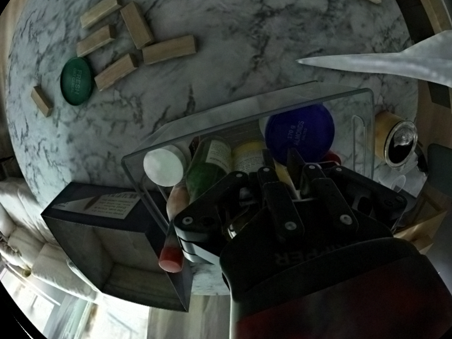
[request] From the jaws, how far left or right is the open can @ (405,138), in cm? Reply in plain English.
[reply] The left-right offset of the open can @ (405,138) with respect to the end effector is 24.7 centimeters to the right.
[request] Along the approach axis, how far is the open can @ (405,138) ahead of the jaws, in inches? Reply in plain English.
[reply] Along the gripper's pointing direction, the open can @ (405,138) lies ahead of the fingertips by 2.9 inches.
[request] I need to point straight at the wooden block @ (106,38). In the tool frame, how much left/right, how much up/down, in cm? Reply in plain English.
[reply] To center the wooden block @ (106,38) on the tool axis, the gripper moves 23.0 centimeters to the left and 15.0 centimeters up.
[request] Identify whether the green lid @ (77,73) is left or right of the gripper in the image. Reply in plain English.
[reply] With the gripper as reference, the green lid @ (77,73) sits to the left.
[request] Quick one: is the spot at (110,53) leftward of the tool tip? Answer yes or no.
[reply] Yes
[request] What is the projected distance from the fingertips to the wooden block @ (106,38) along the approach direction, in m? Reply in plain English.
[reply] Along the tool axis, the wooden block @ (106,38) sits beyond the tool tip by 0.097 meters.
